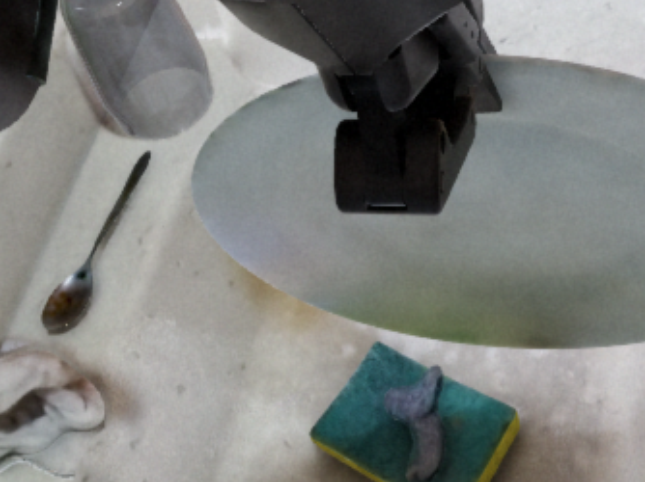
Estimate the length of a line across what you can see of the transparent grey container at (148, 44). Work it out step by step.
Real span ~ 7.8 cm
Edges: (87, 75), (189, 25)
Span in the image = sqrt((189 - 87)**2 + (75 - 25)**2) = 114 px
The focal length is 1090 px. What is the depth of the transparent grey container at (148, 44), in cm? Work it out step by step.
Distance = focal length * real span / span in the image = 1090 * 7.8 / 114 = 74.6 cm
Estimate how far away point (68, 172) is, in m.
0.766
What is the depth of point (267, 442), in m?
0.713
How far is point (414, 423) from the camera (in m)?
0.665
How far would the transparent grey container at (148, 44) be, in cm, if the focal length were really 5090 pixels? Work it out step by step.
Distance = focal length * real span / span in the image = 5090 * 7.8 / 114 = 348.3 cm
